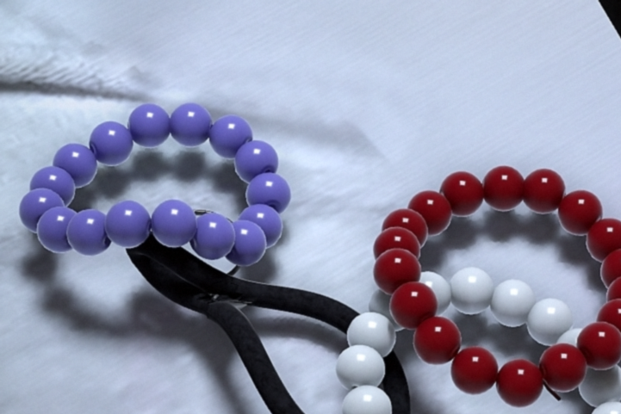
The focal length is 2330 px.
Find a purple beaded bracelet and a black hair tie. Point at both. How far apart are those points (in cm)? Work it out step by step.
Purple beaded bracelet: pixel (37, 218), depth ≈ 50.4 cm
Black hair tie: pixel (188, 281), depth ≈ 49.7 cm
Difference in the image plane ≈ 3.6 cm
Depth difference = 50.4 - 49.7 = 0.7 cm
Straight-line distance = √(difference in the image plane² + depth difference²) = √(3.6² + 0.7²) = 3.7 cm
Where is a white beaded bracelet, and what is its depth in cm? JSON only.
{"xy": [364, 334], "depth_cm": 48.5}
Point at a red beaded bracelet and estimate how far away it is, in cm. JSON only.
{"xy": [617, 312], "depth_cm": 48.7}
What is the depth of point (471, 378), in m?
0.478
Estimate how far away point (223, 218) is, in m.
0.494
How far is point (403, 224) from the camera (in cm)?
50.2
